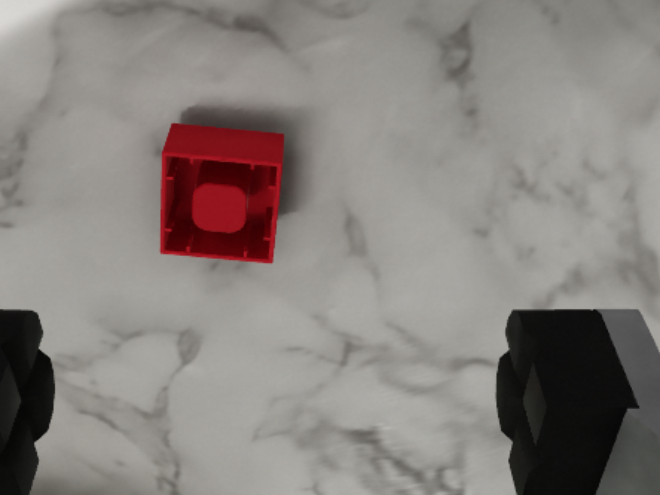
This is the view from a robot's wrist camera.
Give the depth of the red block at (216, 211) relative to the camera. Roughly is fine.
0.23m
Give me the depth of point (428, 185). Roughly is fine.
0.25m
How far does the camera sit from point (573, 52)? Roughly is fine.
0.23m
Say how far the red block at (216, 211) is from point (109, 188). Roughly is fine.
0.04m
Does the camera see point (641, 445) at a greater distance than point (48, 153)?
no
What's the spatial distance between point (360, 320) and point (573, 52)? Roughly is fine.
0.11m
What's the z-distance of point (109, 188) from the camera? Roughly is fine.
0.25m
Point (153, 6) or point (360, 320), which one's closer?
point (153, 6)
